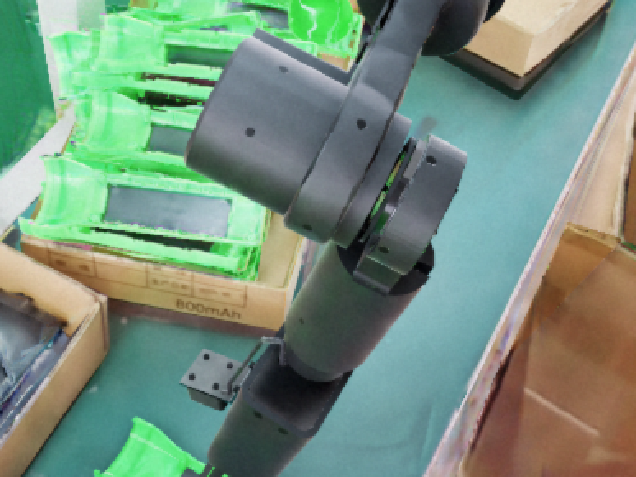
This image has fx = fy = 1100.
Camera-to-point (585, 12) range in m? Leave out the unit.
1.129

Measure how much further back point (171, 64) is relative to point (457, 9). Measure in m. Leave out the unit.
0.343

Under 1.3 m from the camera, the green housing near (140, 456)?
Yep.

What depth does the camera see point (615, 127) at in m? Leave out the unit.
1.131

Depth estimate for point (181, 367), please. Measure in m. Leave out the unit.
0.865

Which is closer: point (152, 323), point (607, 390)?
point (152, 323)

